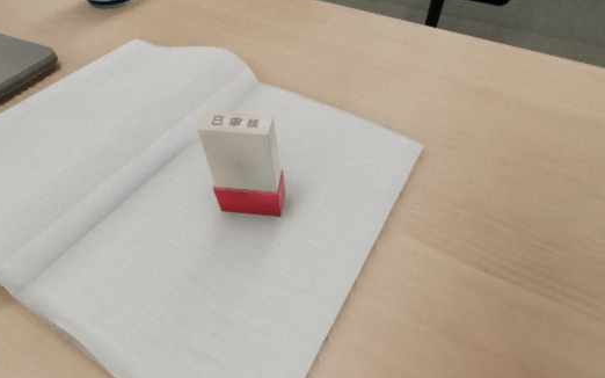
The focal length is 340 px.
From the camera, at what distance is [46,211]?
0.189m

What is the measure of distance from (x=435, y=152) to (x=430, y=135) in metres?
0.018

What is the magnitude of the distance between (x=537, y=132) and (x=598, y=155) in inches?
1.66

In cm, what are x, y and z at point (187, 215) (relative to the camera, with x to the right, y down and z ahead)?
(-6.9, 1.6, 20.6)

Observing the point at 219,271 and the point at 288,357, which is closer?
the point at 288,357

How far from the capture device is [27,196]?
19.0 centimetres

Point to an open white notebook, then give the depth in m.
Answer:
(247, 310), 0.169 m

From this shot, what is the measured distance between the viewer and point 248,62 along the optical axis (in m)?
0.316

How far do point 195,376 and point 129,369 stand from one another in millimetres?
30

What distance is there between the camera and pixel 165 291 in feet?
0.580

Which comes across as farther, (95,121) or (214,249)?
(95,121)

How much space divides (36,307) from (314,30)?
12.66 inches

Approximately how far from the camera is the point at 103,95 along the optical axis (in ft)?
0.866

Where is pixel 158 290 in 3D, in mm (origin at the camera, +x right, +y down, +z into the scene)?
(-74, 52, 177)

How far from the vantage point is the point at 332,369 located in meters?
0.155

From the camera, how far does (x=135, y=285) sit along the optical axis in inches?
7.06

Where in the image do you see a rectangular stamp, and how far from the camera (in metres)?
(233, 146), 0.163 metres

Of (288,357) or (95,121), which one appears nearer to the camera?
(288,357)

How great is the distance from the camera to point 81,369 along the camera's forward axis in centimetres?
15.9
